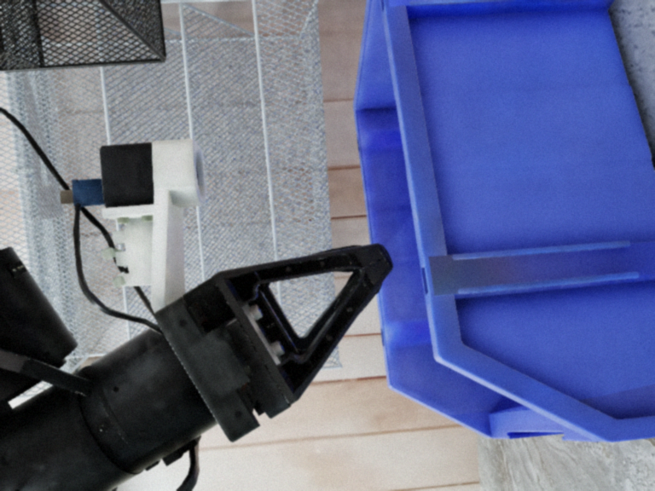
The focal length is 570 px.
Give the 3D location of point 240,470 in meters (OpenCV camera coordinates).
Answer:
(-0.101, 0.260, 0.664)

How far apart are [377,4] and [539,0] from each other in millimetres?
83

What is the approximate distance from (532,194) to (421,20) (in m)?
0.098

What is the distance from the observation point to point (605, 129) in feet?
0.844

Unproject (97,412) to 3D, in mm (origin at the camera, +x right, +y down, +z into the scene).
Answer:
(-104, 76, 261)

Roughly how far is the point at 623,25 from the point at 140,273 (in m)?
0.261

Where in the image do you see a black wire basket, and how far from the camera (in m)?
(31, 65), 0.442 m

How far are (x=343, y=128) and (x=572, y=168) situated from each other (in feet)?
1.307

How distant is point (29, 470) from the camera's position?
256 millimetres

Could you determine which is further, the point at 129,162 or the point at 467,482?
the point at 467,482

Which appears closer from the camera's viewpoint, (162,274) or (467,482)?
(162,274)

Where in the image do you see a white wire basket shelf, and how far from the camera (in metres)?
[265, 130], 0.475 metres

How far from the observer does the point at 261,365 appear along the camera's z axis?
0.249 meters

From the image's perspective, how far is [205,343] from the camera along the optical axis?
0.241m

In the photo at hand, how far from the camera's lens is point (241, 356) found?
0.252 m

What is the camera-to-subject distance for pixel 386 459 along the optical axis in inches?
26.44

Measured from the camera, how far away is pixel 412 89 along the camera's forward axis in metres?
0.248

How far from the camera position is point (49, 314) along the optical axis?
275 millimetres

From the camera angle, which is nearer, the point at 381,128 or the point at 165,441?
the point at 165,441
